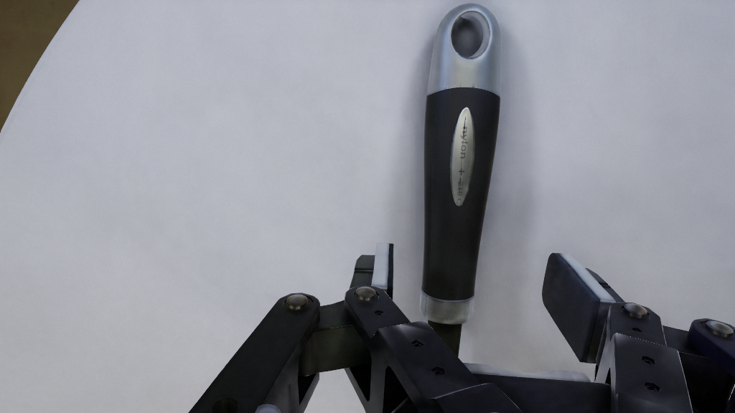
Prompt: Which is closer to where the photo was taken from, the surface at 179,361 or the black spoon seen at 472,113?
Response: the black spoon seen at 472,113

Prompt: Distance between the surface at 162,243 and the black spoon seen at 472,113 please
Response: approximately 161 mm

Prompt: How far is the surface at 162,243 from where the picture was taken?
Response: approximately 216 mm

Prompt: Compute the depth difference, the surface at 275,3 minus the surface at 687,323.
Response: approximately -35 mm

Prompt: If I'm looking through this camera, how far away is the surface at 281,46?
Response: approximately 184 mm

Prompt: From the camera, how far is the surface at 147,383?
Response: approximately 244 mm

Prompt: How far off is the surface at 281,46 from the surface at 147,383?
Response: approximately 199 mm

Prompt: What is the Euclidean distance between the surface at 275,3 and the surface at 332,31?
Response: approximately 26 mm

